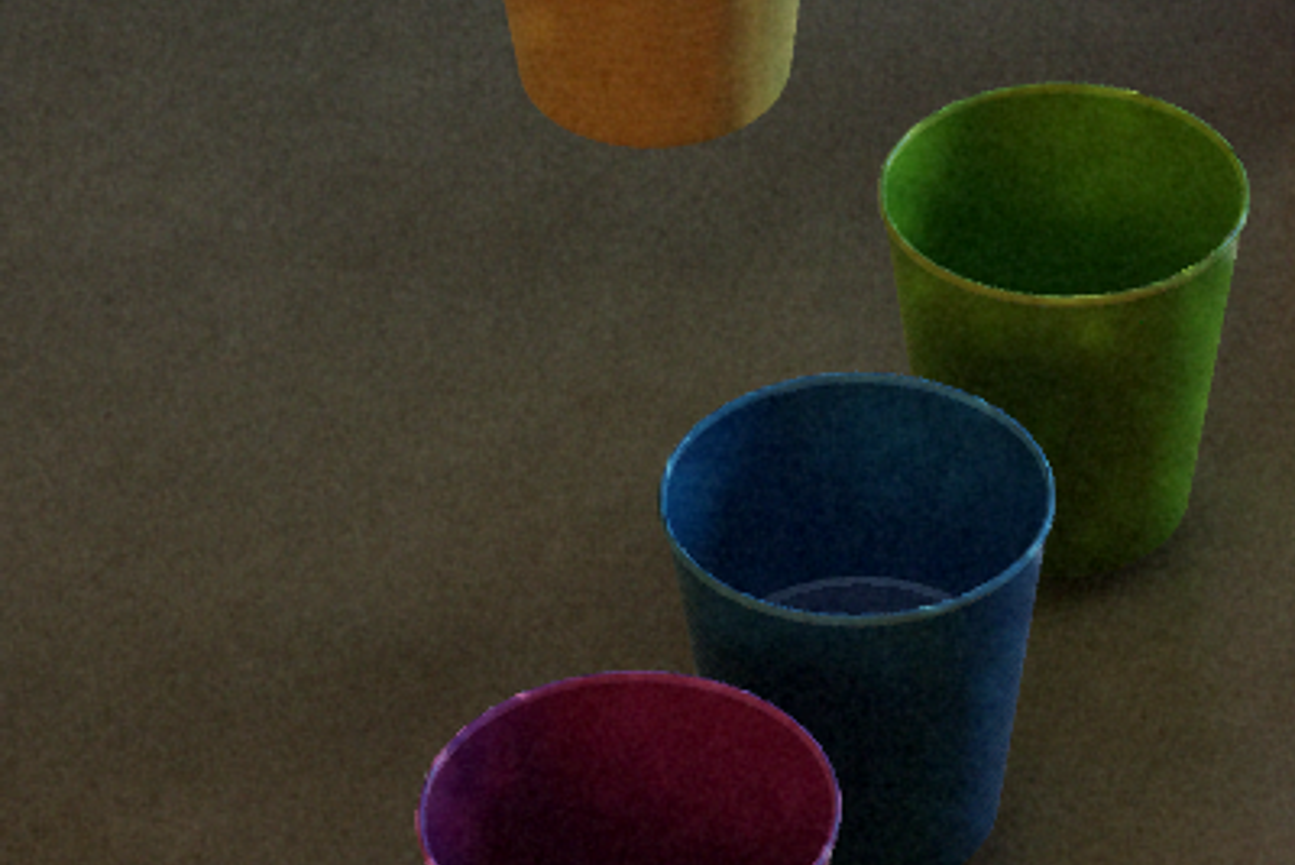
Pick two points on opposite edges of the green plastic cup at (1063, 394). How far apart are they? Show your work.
Physical size ≈ 10.2 cm
Endpoints: (1063, 85), (1063, 576)
Apparent size = 576 - 85 = 491 px
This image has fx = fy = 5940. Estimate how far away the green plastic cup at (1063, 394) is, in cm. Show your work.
Depth = focal length × physical size / apparent size = 5940 × 10.2 / 491 = 123.4 cm
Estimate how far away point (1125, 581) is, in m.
1.245
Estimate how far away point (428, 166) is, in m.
1.348
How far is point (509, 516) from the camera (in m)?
1.254
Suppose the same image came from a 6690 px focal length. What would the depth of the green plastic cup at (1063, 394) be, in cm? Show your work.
Depth = focal length × physical size / apparent size = 6690 × 10.2 / 491 = 139.0 cm
